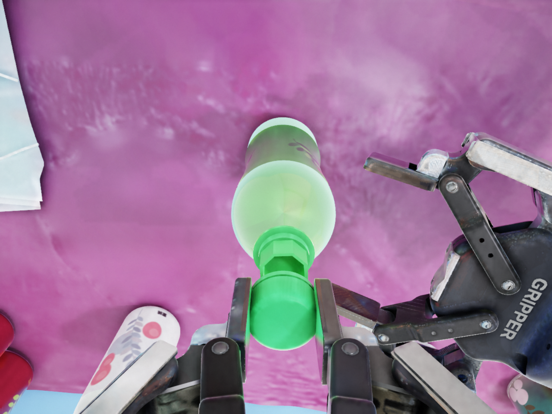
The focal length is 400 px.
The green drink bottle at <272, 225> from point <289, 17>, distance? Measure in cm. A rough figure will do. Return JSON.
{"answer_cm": 20}
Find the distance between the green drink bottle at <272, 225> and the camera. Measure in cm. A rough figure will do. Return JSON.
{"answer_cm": 21}
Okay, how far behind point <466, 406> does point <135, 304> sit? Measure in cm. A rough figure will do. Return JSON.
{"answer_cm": 35}
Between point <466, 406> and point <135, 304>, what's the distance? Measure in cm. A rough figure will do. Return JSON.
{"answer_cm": 41}
